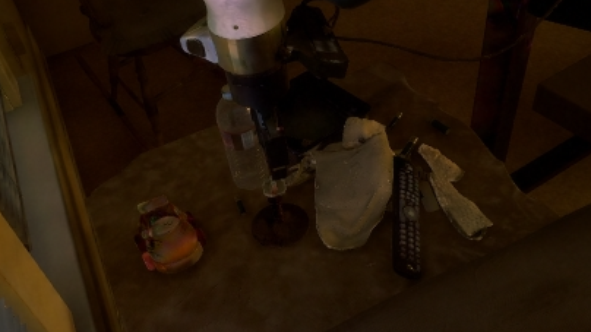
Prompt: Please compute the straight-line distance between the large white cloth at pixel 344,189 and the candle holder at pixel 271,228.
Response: It comes to 0.13 m.

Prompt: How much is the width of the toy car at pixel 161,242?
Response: The toy car at pixel 161,242: about 0.10 m.

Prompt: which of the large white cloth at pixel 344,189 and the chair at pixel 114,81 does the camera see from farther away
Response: The chair.

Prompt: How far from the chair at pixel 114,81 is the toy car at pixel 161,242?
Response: Approximately 1.37 m.

